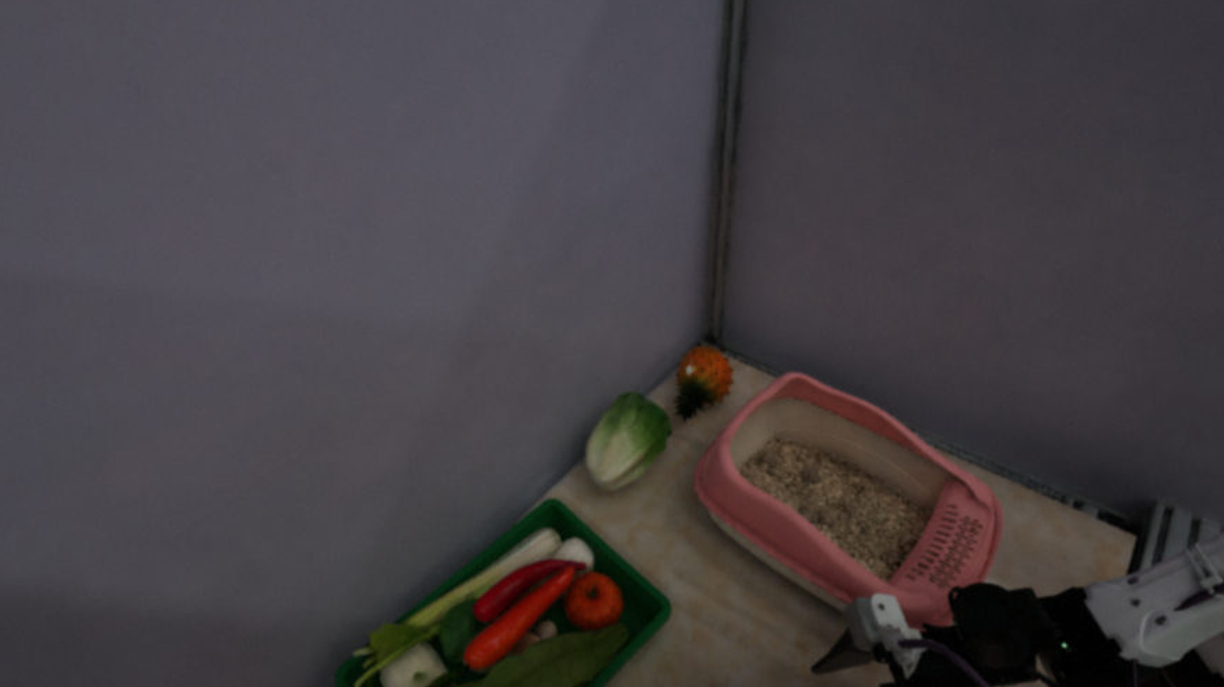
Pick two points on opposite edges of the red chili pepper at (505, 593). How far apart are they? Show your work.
True size ≈ 14.0 cm
Opposite edges: (472, 612), (565, 561)
Size in the image = √((565 − 472)² + (612 − 561)²) = 106 px
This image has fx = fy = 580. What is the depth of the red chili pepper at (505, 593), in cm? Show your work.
Distance from the camera = focal length × true size ÷ size in the image = 580 × 14.0 ÷ 106 = 76.6 cm
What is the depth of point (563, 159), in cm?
71.5
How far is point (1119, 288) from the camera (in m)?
0.729
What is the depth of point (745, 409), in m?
0.853
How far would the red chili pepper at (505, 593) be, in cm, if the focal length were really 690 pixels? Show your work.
Distance from the camera = focal length × true size ÷ size in the image = 690 × 14.0 ÷ 106 = 91.1 cm
